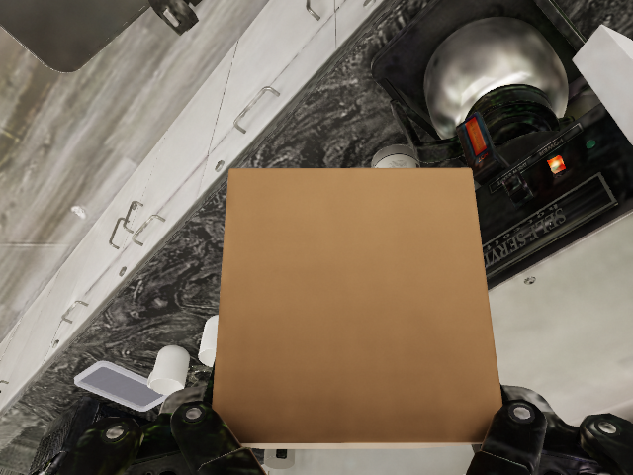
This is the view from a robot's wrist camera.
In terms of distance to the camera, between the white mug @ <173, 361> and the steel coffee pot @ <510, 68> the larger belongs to the white mug.
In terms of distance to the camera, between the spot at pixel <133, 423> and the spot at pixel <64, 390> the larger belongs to the spot at pixel <64, 390>.
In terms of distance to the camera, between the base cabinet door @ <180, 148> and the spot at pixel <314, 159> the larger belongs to the base cabinet door @ <180, 148>.
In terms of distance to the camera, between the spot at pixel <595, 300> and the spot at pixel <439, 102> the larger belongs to the spot at pixel <439, 102>.
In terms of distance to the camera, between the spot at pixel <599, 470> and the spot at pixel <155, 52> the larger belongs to the spot at pixel <155, 52>.
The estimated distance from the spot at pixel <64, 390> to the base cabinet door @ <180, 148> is 28.1 inches.
